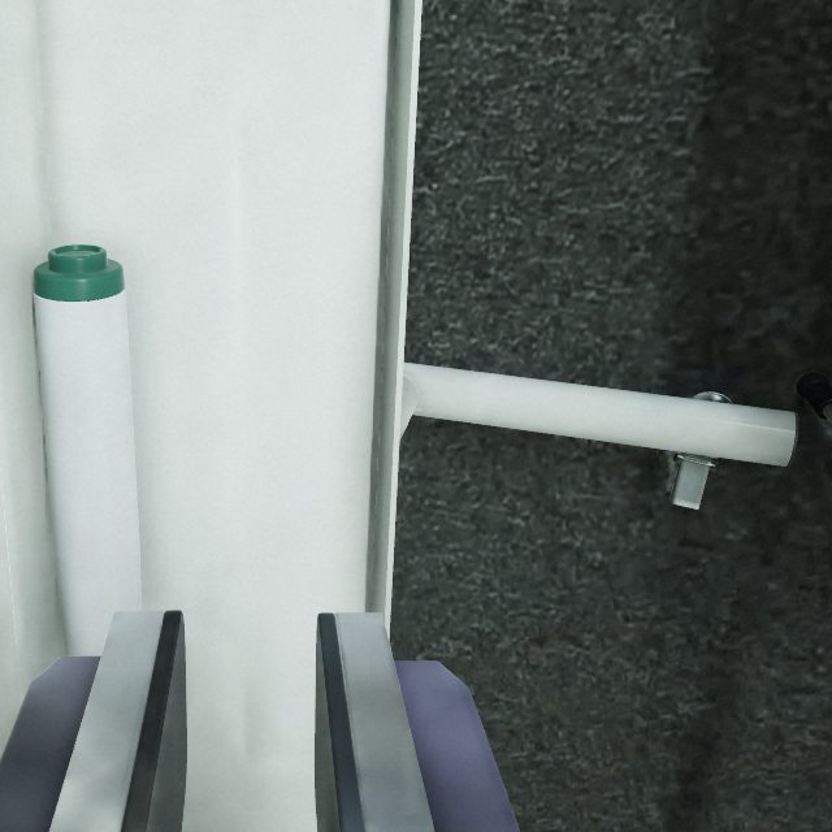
Estimate how much forward motion is left before the fingertips draw level with pixel (x=289, y=597). Report lengths in centimeters. Roughly is fine.

12

How far is it, along the gripper's heading, from the fingertips to pixel (x=89, y=553)? Report lengths in centimeters. Roughly is fine.

11

Camera view: pixel (x=89, y=553) left or right of the gripper?

left

How should the TCP move, along its own three axes, to reach pixel (x=403, y=315)? Report lengths in centimeters. Roughly is fine.

right: 3, then up: 2, then forward: 10

